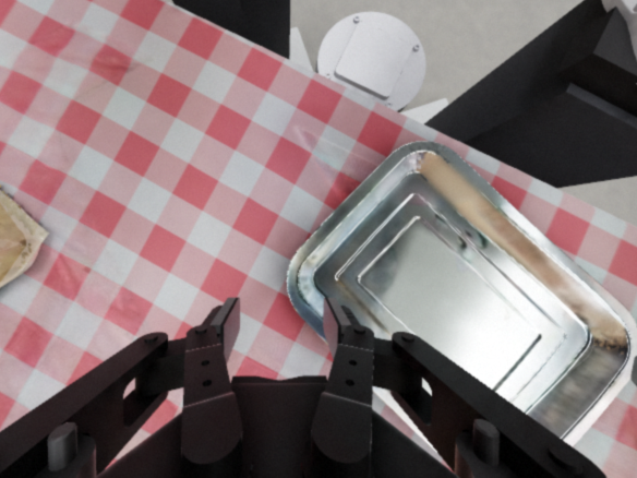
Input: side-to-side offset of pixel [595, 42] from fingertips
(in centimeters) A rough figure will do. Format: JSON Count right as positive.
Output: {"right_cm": 26}
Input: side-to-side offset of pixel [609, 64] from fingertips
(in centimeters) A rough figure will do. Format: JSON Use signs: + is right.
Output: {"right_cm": 26}
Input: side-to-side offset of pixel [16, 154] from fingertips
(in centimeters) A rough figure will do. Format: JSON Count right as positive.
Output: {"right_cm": -23}
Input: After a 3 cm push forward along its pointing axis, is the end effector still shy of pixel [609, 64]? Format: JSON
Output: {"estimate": true}
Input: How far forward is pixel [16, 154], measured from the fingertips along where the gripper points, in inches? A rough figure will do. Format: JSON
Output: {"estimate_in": 3}
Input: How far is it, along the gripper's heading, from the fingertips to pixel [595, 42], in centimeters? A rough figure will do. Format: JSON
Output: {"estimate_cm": 5}
